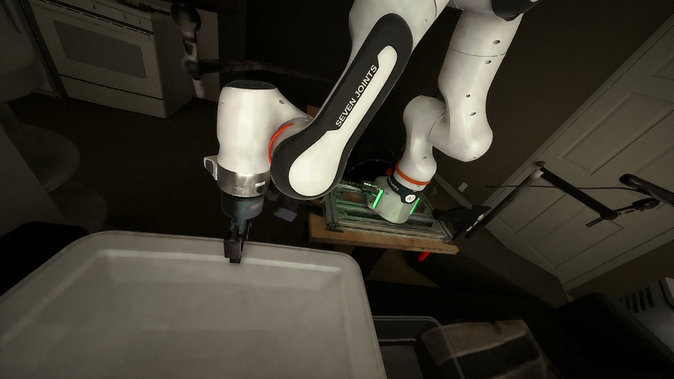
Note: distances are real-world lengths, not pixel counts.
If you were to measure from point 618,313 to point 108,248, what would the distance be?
1.810 metres

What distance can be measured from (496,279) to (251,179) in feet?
5.422

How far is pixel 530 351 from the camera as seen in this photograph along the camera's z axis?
2.280 feet

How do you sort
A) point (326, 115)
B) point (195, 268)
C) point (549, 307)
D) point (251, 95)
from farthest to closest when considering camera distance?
point (549, 307) > point (195, 268) > point (251, 95) > point (326, 115)

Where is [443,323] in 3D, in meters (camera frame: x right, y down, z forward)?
(0.398, 0.499, 0.762)

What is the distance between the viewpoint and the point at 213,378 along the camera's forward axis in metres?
0.294

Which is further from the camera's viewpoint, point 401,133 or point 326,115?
point 401,133

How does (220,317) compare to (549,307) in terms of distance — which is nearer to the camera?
(220,317)

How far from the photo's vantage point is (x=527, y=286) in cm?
128.9

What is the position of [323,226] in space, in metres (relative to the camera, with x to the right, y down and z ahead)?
(-0.045, 0.124, 0.682)

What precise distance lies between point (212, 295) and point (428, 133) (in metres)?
0.626

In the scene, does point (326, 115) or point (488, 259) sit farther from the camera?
point (488, 259)

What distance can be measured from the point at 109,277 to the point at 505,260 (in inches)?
76.05

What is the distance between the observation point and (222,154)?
1.050 ft

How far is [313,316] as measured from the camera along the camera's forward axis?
400 mm

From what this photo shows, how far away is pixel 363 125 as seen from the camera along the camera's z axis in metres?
0.262

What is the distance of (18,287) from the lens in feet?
1.003

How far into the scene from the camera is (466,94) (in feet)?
1.482

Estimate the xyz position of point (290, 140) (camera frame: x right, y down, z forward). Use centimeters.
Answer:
(-5.7, -6.0, 25.1)

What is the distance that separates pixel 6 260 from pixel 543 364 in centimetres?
152.1

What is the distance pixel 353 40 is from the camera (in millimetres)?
256

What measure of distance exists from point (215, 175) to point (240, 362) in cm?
30.1

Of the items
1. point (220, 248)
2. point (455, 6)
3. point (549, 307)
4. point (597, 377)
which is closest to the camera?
point (455, 6)
